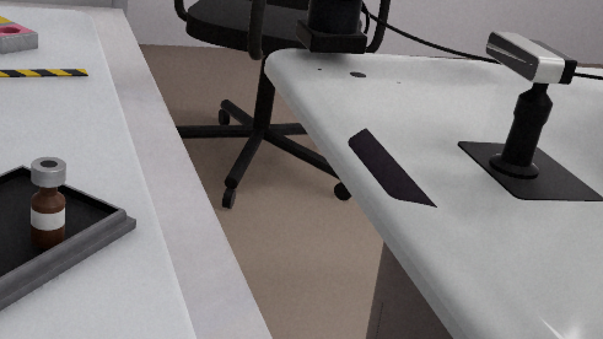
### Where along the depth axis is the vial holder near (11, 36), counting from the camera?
605 mm

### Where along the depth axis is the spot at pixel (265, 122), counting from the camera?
2250 mm

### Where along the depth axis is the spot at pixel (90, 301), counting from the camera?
333 mm

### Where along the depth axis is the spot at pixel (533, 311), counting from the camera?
459 mm

